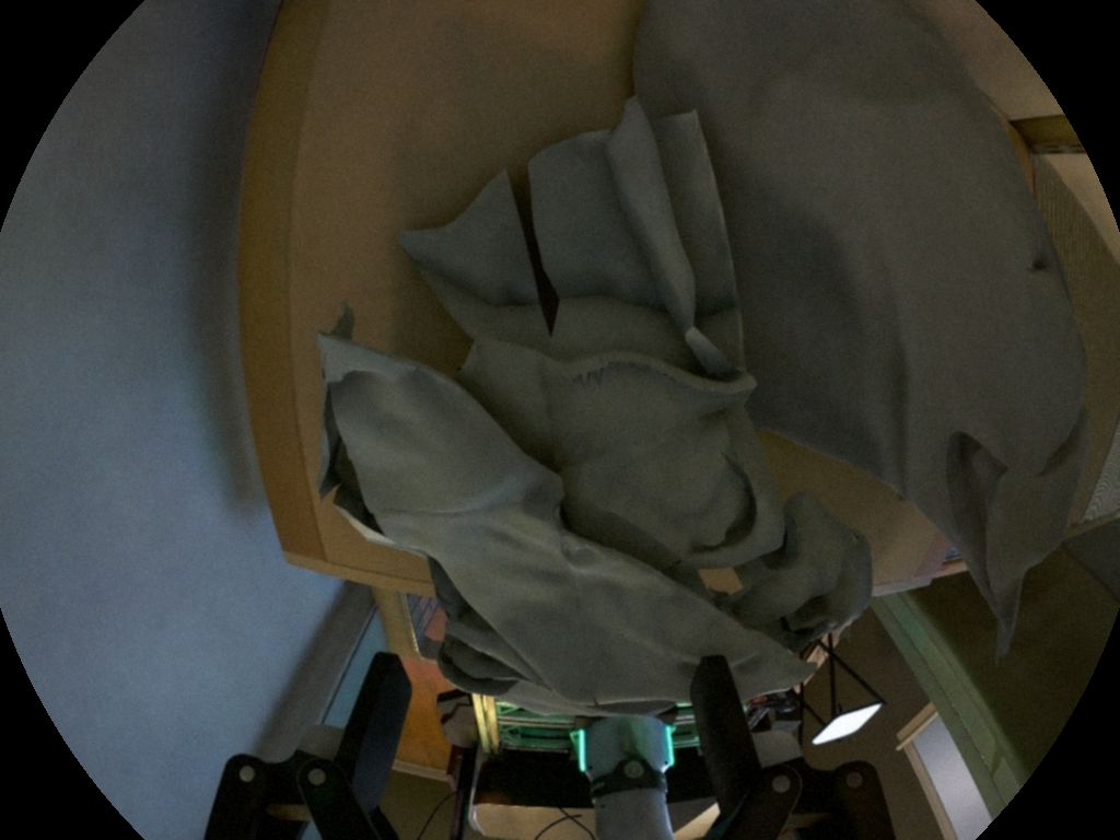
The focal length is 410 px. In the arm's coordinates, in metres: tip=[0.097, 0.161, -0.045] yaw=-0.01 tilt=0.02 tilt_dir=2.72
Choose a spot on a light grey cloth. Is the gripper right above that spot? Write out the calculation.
Light grey cloth: pixel (613, 232)
Spot straight below the gripper: (552, 592)
Error right in the picture: about 0.023 m
Error up in the picture: about 0.121 m
Picture right, in the arm's axes = (cos(yaw), sin(yaw)) = (cos(-0.01), sin(-0.01)) = (1.000, -0.010)
Picture up, in the arm's axes = (-sin(yaw), cos(yaw)) = (0.010, 1.000)
Move = error right * picture right + error up * picture up = 0.023 * (1.000, -0.010) + 0.121 * (0.010, 1.000) = (0.024, 0.121) m
Goal = tip + move = (0.097, 0.161) + (0.024, 0.121) = (0.121, 0.282) m
Distance to move = sqrt(0.024^2 + 0.121^2) = 0.123 m
Lined up (within 0.02 m)? 0.123 >= 0.02, so no
